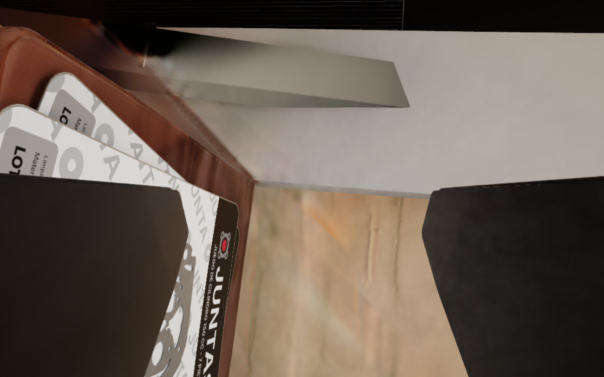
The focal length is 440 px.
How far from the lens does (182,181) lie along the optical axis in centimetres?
36.4

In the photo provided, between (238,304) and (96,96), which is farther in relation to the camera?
(238,304)

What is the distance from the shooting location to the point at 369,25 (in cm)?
78.8

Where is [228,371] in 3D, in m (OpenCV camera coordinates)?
(-0.091, 0.227, 0.540)

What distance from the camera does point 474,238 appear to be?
62 millimetres

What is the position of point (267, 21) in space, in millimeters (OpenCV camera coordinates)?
(-65, -312, 814)

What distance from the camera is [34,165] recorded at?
20.4cm

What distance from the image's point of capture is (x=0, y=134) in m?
0.183

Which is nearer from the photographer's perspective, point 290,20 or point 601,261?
point 601,261

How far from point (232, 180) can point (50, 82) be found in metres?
0.290

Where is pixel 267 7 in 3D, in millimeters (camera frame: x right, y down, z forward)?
(-61, -321, 771)

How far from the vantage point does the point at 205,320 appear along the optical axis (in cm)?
44.2

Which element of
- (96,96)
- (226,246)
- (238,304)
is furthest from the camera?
(238,304)

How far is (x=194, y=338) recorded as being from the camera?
0.418 m

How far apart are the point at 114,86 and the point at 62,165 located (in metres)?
0.077

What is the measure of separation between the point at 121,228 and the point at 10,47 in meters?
0.196

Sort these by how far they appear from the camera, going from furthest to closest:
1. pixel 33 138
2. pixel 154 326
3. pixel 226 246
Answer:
1. pixel 226 246
2. pixel 33 138
3. pixel 154 326

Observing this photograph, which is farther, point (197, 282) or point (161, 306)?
point (197, 282)

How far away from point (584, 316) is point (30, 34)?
0.249m

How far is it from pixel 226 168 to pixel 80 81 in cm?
24.9

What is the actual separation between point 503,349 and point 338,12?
0.779m

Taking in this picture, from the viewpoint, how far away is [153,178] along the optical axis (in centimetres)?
31.7

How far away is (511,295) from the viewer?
52 millimetres
